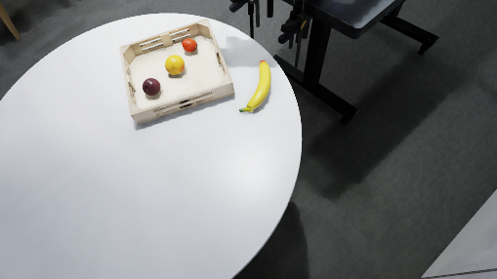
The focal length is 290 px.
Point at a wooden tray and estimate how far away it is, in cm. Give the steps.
Location: (211, 75)
Edges: (126, 87), (222, 55)
Span in the image = √((222 − 126)² + (87 − 55)²) = 101 px
Actual span ≈ 30.3 cm
Distance from the camera = focal length × actual span / span in the image = 290 × 30.3 / 101 = 87.0 cm
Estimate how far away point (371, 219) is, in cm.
135.3
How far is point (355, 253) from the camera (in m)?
1.302
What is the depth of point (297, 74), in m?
1.617
